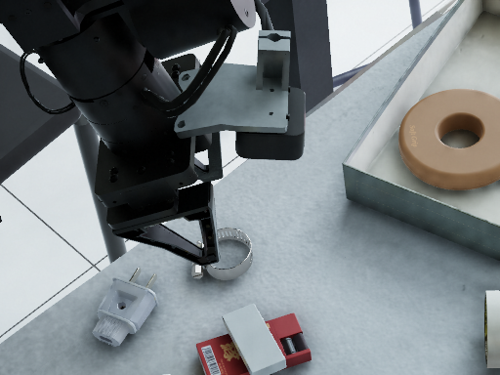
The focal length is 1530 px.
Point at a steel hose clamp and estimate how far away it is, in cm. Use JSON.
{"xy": [236, 269], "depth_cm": 105.2}
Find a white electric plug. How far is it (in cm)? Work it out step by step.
Pixel: (116, 310)
Edge pixels: (105, 296), (147, 316)
Size in the image = sqrt((147 - 105)^2 + (316 - 296)^2) = 47 px
Actual size ≈ 3.1 cm
Distance = focal length * actual size / size in the image = 1530 * 3.1 / 47 = 100.9 cm
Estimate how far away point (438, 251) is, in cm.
105.7
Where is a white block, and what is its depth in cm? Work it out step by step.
Pixel: (243, 330)
Edge pixels: (237, 350), (270, 333)
Size in the image = sqrt((270 - 237)^2 + (350 - 333)^2) = 37 px
Actual size ≈ 2.5 cm
Distance = focal length * actual size / size in the image = 1530 * 2.5 / 37 = 103.4 cm
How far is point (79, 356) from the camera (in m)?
1.028
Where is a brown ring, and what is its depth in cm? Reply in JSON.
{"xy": [432, 151], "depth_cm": 108.6}
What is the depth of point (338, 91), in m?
1.166
